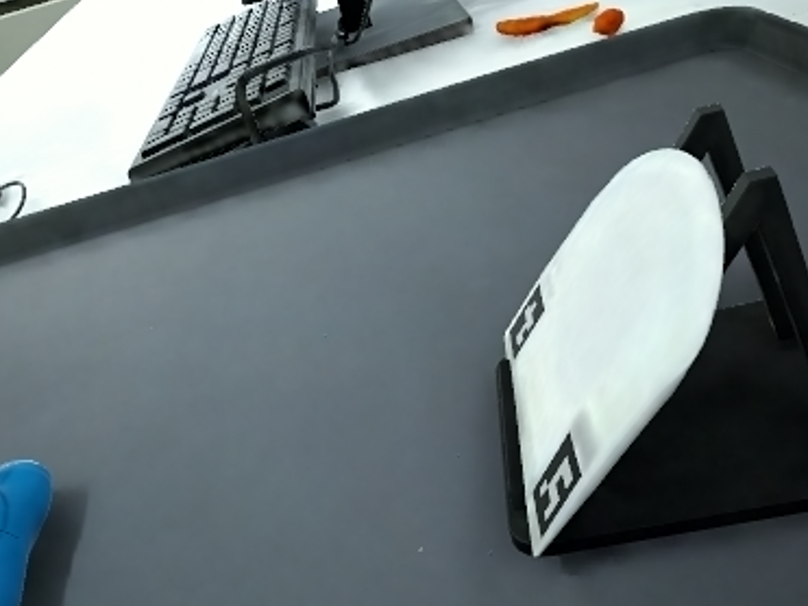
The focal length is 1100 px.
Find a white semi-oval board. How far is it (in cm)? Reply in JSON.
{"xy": [652, 314], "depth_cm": 27.0}
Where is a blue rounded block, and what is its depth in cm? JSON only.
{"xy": [3, 498], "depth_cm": 34.5}
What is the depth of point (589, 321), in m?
0.31
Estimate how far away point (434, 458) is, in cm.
33.9
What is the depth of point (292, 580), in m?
0.30
